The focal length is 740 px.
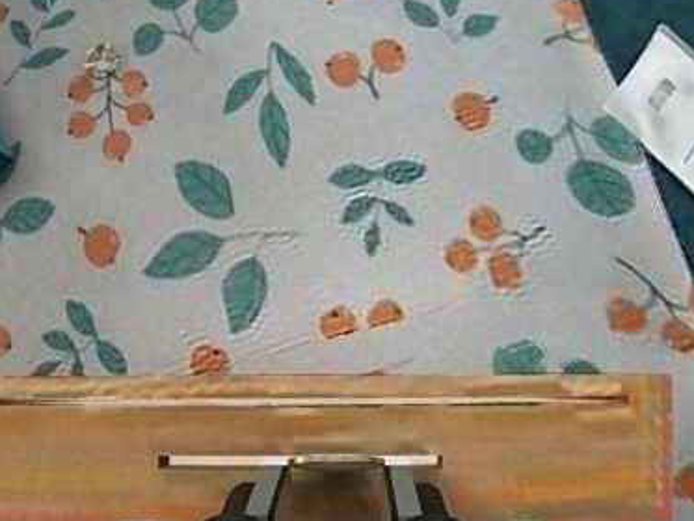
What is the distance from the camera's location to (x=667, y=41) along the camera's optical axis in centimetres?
44.7

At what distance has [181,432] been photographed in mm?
197

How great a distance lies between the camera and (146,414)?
0.20 meters

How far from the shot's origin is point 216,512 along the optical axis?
19.3 cm

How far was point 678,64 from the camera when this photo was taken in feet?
1.46

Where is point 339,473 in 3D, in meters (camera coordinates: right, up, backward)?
(-0.002, -0.058, -0.195)

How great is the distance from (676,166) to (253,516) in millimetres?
383

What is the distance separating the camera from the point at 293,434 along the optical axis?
19.7 cm

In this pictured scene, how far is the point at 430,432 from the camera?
0.644 feet

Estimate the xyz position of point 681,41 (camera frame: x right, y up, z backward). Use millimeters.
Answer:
(221, 151, -448)

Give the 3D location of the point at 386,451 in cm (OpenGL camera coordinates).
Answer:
(1.1, -5.2, -19.6)

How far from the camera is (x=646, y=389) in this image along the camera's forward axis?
0.20m

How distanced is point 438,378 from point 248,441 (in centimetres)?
5.5

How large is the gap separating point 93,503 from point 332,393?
0.07 m

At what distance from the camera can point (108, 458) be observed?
0.20 m
